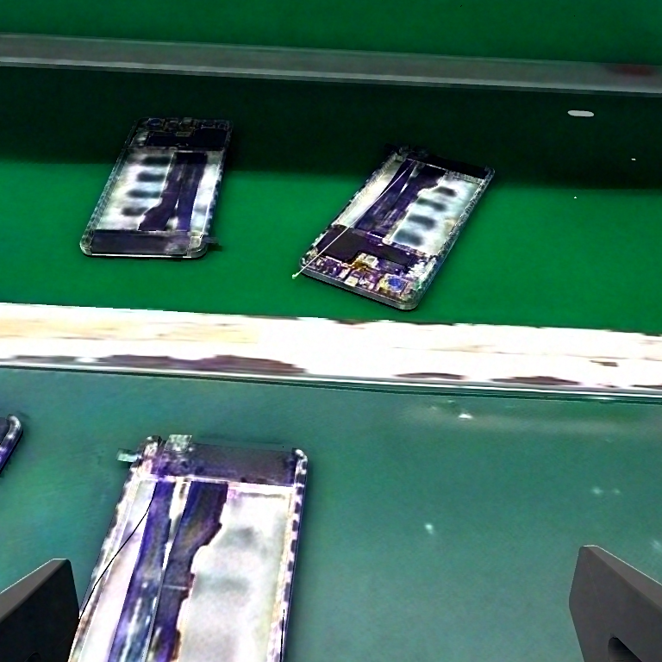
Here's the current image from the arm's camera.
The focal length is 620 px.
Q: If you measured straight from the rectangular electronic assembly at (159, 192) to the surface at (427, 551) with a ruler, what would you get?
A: 29.0 cm
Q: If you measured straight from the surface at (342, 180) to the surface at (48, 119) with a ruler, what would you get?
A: 24.3 cm
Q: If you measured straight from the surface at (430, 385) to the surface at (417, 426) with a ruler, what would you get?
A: 2.4 cm
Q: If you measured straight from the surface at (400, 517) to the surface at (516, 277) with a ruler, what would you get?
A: 17.8 cm
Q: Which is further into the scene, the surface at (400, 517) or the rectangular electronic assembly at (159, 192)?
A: The rectangular electronic assembly at (159, 192)
